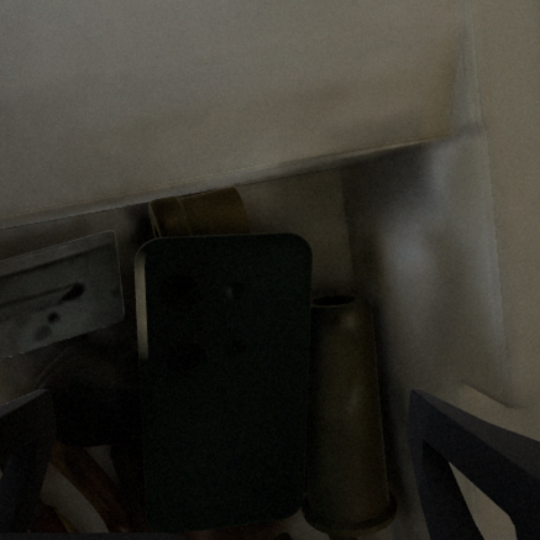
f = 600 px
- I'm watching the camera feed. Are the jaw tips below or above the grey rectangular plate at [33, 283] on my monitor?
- below
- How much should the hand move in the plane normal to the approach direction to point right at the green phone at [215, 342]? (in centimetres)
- 1.3 cm to the left and 4.5 cm down
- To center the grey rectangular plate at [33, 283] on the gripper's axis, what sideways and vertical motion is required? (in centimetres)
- 10.3 cm to the left and 2.3 cm down
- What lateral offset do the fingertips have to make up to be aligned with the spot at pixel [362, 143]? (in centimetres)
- 4.1 cm to the right
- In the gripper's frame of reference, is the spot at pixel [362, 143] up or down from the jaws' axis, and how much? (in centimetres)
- 6.0 cm up
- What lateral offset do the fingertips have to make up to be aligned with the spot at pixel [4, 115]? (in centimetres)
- 6.2 cm to the left
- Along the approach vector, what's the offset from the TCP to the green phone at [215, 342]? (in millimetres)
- ~116 mm
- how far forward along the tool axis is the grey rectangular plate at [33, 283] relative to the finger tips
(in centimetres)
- ~13.7 cm
